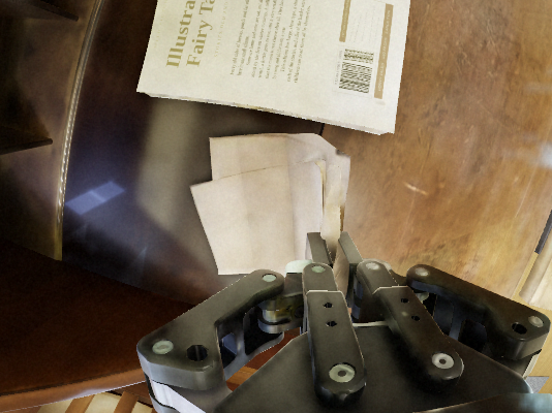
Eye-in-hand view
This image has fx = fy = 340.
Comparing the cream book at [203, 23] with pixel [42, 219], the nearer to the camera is the cream book at [203, 23].
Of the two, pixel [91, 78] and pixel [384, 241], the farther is pixel [384, 241].
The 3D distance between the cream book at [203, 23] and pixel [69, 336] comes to 265 millimetres.
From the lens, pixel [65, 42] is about 250 millimetres away.
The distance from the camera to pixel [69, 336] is 219 millimetres.
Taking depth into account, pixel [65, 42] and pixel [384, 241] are 359 millimetres apart.
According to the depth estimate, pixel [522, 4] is 258 millimetres from the camera.
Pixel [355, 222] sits 306 millimetres from the camera.
